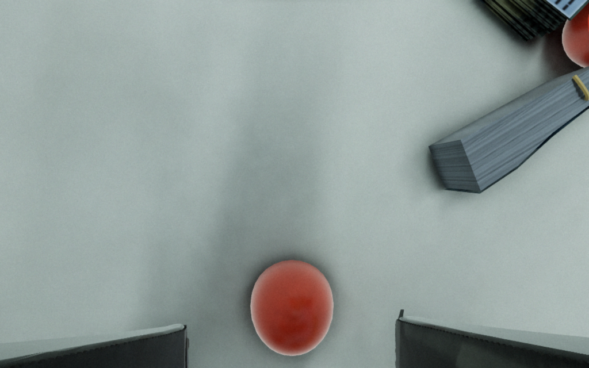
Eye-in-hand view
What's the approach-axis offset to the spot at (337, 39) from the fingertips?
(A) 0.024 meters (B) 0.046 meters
(B)

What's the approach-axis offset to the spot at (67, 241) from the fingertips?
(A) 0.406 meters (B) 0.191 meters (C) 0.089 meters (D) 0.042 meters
(D)

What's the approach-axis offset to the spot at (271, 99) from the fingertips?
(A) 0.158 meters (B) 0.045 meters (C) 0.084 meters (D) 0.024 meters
(B)

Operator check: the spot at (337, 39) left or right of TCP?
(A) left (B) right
(B)

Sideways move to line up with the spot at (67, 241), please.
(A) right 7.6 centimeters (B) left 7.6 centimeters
(B)

